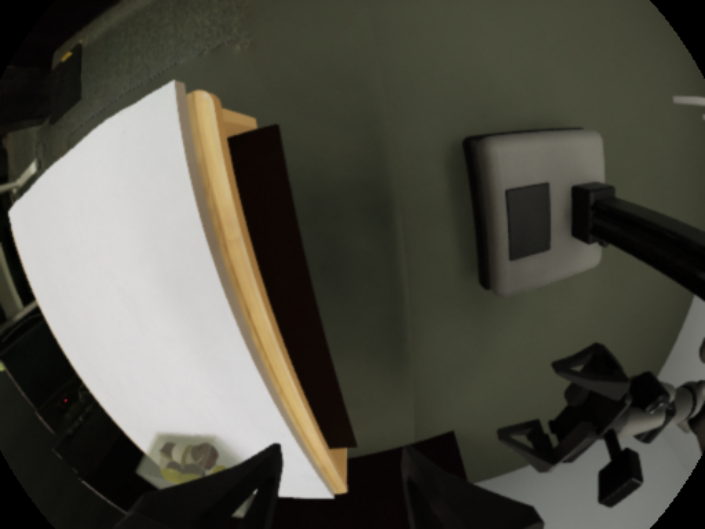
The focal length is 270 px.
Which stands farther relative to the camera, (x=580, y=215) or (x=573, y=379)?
(x=580, y=215)

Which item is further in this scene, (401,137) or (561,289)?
(561,289)

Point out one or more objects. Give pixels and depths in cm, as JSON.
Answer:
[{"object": "clear plastic case", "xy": [189, 458], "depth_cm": 32.7}]

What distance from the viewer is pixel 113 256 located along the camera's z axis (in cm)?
24.6

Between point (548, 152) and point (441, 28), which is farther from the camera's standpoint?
point (441, 28)

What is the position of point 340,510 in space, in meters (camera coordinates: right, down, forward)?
(-0.063, 1.328, 1.063)

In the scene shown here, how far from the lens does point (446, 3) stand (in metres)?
0.55

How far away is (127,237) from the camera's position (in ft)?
0.78

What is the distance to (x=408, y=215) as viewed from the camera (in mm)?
837

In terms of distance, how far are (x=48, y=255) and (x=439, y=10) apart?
1139mm

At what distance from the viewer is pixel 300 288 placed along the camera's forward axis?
1.361 ft

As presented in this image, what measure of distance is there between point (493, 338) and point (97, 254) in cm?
126.0

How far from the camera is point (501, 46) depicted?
60.1 centimetres

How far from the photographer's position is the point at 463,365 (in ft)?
3.57

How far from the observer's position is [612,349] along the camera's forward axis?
1.13 metres

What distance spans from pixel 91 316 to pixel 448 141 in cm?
95.1

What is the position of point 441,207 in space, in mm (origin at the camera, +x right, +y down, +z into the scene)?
(281, -181, 825)

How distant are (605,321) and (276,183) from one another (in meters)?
1.70
